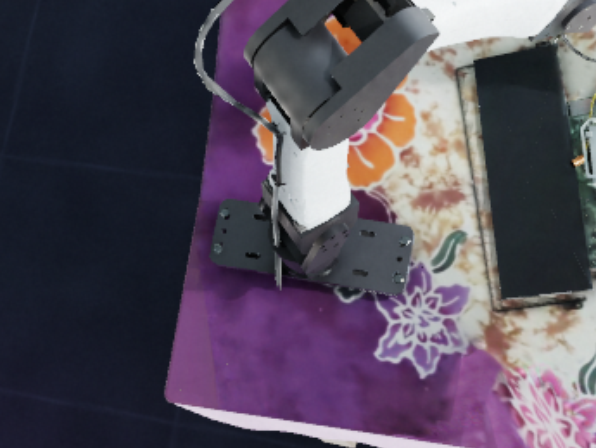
Operator: Which is further off, the spot at pixel (249, 85) or the spot at pixel (123, 18)?
(A) the spot at pixel (249, 85)
(B) the spot at pixel (123, 18)
Robot: (B)
Operator: Please tell me the depth of the spot at pixel (562, 118) as seen from the camera.
(A) 0.77 meters
(B) 1.33 meters
Robot: (B)
Operator: The spot at pixel (520, 121) is how far from the camera?
(A) 1.34 meters
(B) 0.26 meters
(C) 0.45 meters
(D) 0.77 meters
Robot: (A)
Operator: Please tell me the depth of the spot at pixel (152, 343) as seen from the camera.
(A) 2.12 meters
(B) 0.49 meters
(C) 1.02 meters
Robot: (A)
Operator: Need depth of the spot at pixel (289, 189) from the camera.
(A) 1.60 meters
(B) 1.13 meters
Robot: (B)
